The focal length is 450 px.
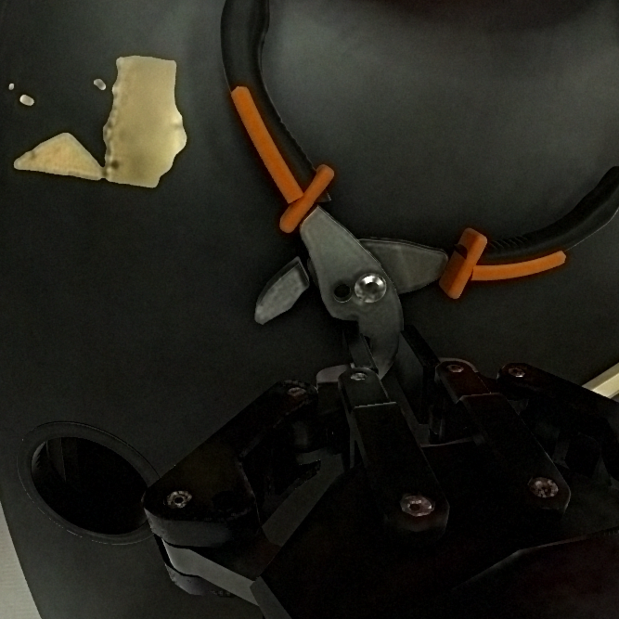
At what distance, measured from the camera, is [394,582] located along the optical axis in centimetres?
6.2

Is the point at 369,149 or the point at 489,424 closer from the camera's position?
the point at 489,424

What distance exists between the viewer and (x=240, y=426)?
0.105 meters

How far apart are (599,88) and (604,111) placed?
10mm

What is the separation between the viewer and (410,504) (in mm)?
72

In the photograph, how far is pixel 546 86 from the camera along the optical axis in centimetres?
14.9

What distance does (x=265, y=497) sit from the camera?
10.6cm

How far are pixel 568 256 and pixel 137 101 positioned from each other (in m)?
0.185

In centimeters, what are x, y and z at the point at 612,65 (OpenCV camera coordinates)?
(12.9, -10.9, 14.5)

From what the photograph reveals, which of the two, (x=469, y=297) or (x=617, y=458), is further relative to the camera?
(x=469, y=297)

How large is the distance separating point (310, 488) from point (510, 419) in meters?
0.140

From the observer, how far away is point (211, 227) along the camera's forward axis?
0.163 m

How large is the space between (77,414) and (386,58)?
199 mm

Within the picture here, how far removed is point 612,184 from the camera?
0.143 meters

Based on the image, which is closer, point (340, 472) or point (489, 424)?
point (489, 424)

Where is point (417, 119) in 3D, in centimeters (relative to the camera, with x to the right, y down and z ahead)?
(3.9, -7.1, 15.3)

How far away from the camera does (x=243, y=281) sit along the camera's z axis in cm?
17.1
